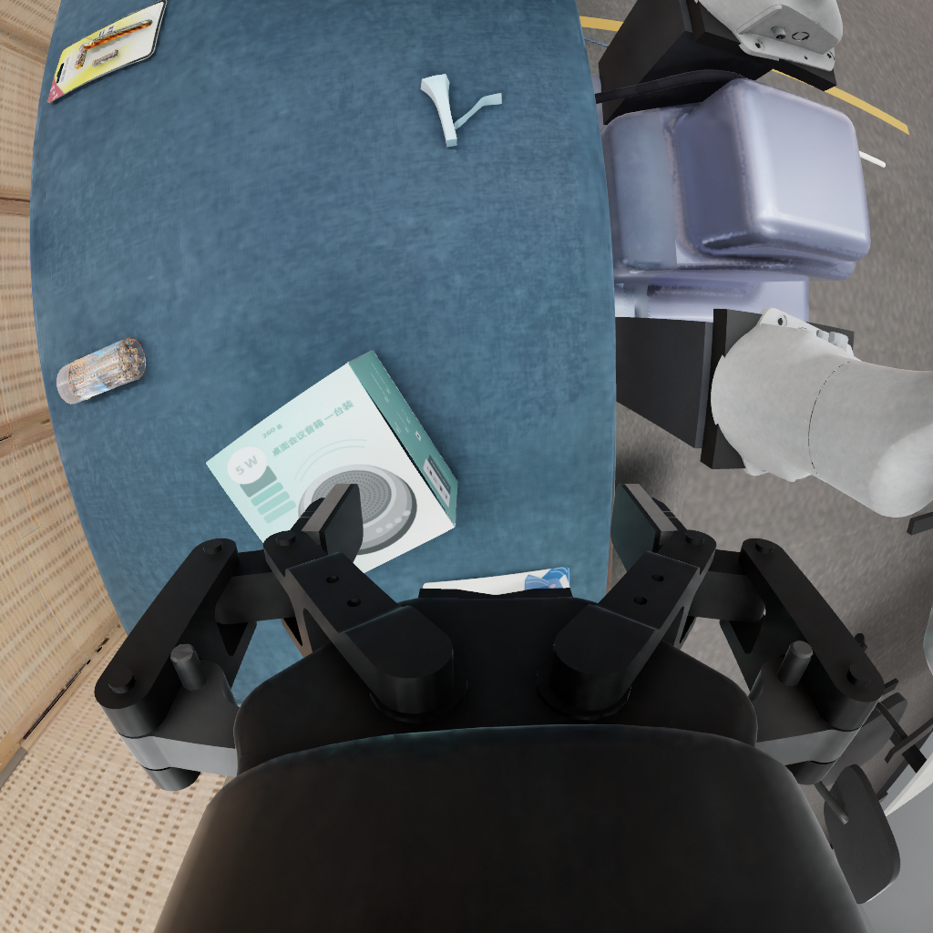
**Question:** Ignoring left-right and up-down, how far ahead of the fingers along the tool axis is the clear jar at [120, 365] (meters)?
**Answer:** The clear jar at [120, 365] is 0.236 m ahead.

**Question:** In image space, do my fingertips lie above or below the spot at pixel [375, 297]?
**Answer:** The fingertips appear below the spot at pixel [375, 297] in the picture.

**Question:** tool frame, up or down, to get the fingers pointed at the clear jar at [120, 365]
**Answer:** It's up.

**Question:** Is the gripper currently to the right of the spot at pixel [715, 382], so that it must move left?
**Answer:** No.

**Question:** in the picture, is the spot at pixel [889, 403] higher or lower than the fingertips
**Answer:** In the picture, the spot at pixel [889, 403] appears higher than the fingertips.

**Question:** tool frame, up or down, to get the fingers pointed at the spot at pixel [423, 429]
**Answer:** You'd move down.

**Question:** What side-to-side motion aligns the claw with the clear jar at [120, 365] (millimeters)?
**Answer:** That's 370 mm left.

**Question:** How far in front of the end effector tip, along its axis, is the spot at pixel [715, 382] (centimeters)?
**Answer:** About 28.2 cm.

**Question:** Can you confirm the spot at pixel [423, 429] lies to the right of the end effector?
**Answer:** No.

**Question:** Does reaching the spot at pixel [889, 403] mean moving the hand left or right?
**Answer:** Right, no doubt.

